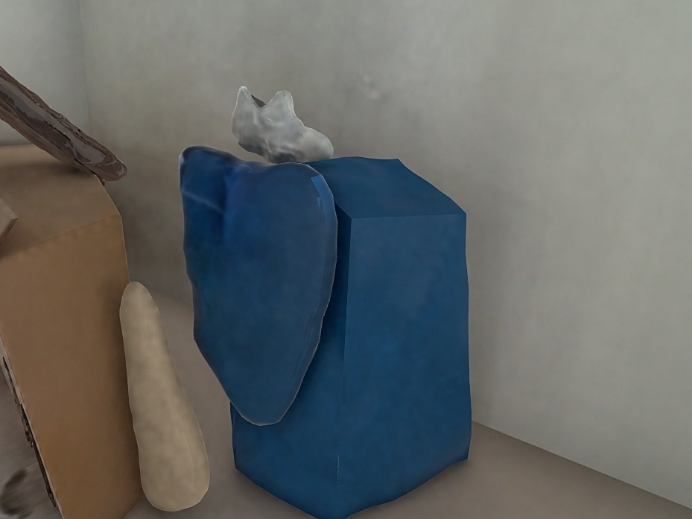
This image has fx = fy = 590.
**Question:** i need the depth for the dark reddish-brown slab at [26, 115]
Report lengths in cm.
**Answer:** About 39 centimeters.

**Question:** So how far away from us is the blue bag at [283, 304] in this picture (cm)?
**Answer:** About 25 centimeters.

**Question:** distance camera the beige elongated teardrop at [174, 427]
Report lengths in cm.
**Answer:** About 27 centimeters.

**Question:** The spot at [135, 196] is how far from the camera (cm)?
**Answer:** About 58 centimeters.

